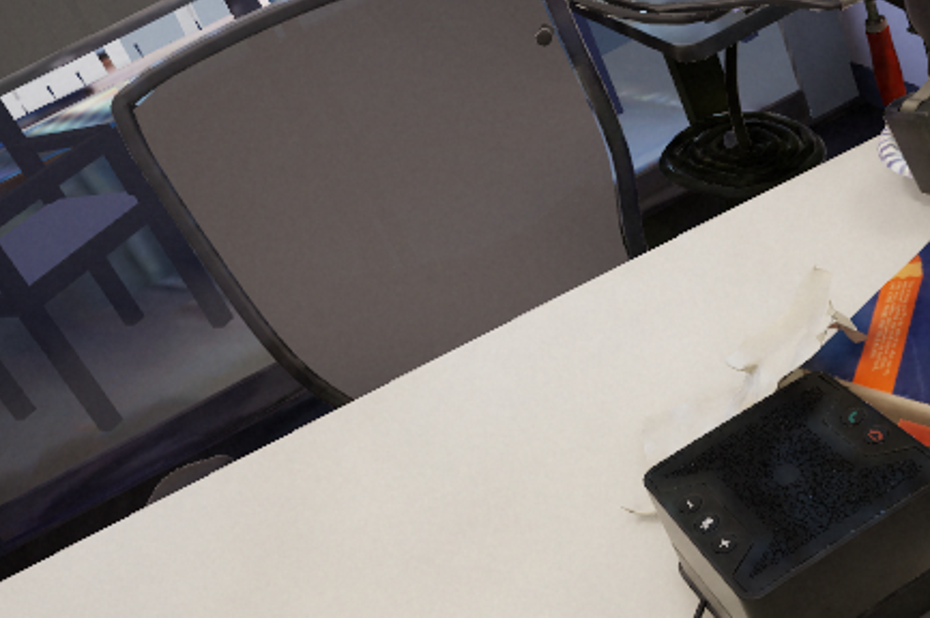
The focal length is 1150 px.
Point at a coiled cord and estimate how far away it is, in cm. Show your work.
Pixel: (744, 146)
Opposite edges: (723, 55), (748, 156)
Size in pixels = sqrt((748 - 723)^2 + (156 - 55)^2) = 104 px
Actual size: about 11.6 cm
Depth = focal length * actual size / size in pixels = 1150 * 11.6 / 104 = 128.3 cm
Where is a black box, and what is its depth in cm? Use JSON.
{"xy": [853, 546], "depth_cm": 51.6}
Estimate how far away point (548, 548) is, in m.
0.698
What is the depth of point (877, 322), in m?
0.682
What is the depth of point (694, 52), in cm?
92.0
